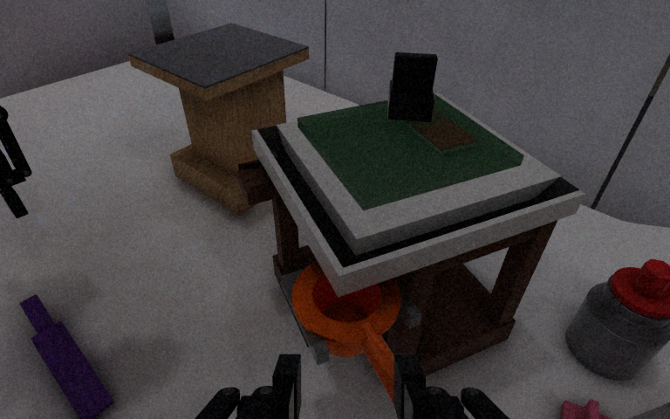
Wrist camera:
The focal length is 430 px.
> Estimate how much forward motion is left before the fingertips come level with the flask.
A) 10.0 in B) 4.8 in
B
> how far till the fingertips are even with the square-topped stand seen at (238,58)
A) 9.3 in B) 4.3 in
A
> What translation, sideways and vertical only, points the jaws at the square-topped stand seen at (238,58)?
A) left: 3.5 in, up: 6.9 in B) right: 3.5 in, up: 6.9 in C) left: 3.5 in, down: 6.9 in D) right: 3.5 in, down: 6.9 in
A
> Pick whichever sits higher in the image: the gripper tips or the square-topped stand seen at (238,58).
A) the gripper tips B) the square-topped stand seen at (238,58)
B
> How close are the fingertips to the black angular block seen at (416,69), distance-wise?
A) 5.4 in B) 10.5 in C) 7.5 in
C
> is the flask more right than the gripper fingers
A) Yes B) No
A
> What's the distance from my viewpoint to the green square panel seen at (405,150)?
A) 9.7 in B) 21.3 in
A
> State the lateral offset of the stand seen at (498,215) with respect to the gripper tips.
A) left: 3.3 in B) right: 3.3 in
B
